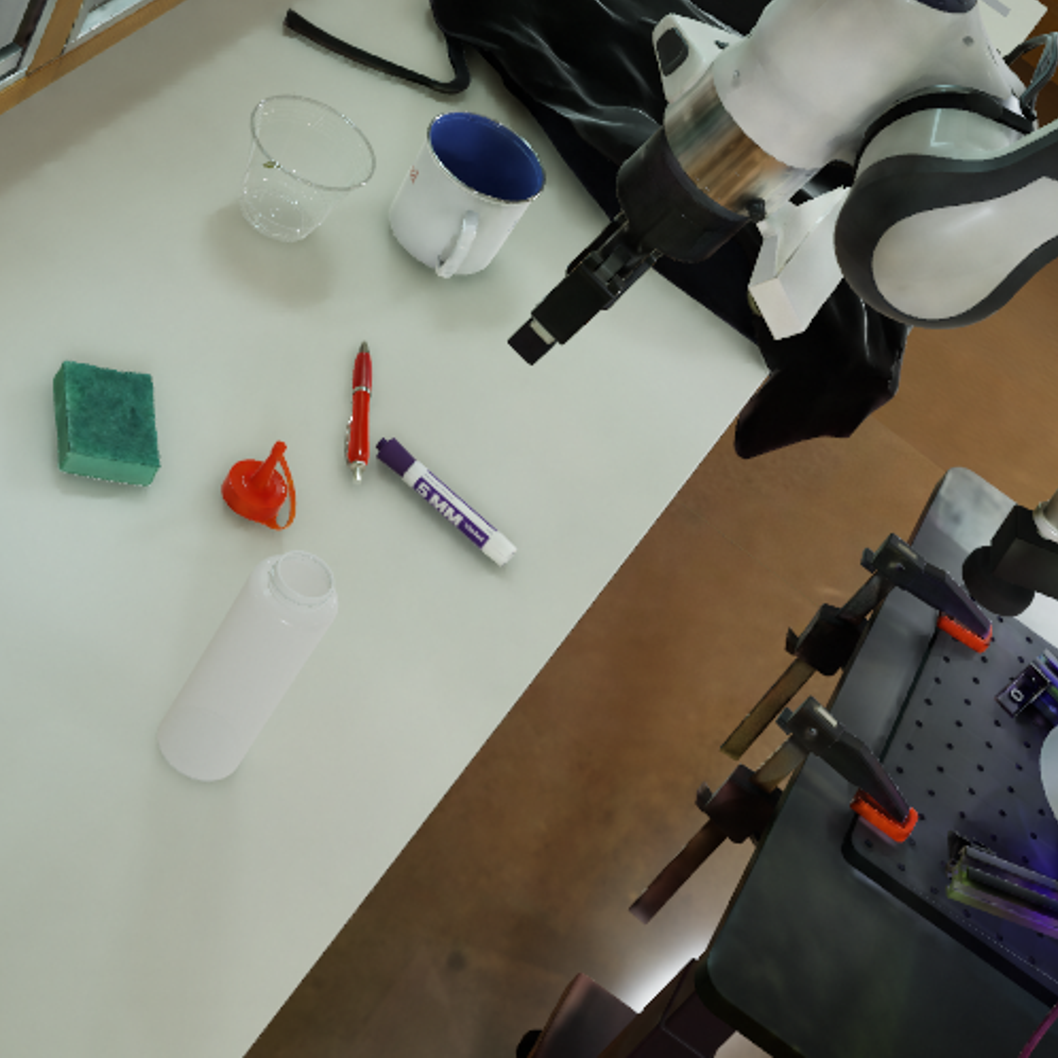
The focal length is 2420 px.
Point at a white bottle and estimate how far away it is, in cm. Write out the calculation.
Position in the image: (224, 721)
Edges: (210, 639), (286, 689)
Size in pixels = √((286 − 210)² + (689 − 639)²) = 91 px
True size ≈ 5.1 cm
Distance = focal length × true size / size in pixels = 2420 × 5.1 / 91 = 135.6 cm
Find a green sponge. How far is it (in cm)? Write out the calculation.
Position in the image: (100, 404)
Edges: (57, 427), (154, 420)
Size in pixels = √((154 − 57)² + (427 − 420)²) = 97 px
True size ≈ 6.2 cm
Distance = focal length × true size / size in pixels = 2420 × 6.2 / 97 = 154.7 cm
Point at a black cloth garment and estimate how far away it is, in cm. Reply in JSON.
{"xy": [593, 66], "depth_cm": 207.2}
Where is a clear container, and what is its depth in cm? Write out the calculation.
Position in the image: (292, 149)
Edges: (242, 213), (341, 113)
Size in pixels = √((341 − 242)² + (213 − 113)²) = 141 px
True size ≈ 10.4 cm
Distance = focal length × true size / size in pixels = 2420 × 10.4 / 141 = 178.5 cm
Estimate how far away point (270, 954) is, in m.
1.36
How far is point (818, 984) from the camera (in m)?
1.44
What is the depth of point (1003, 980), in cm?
152.2
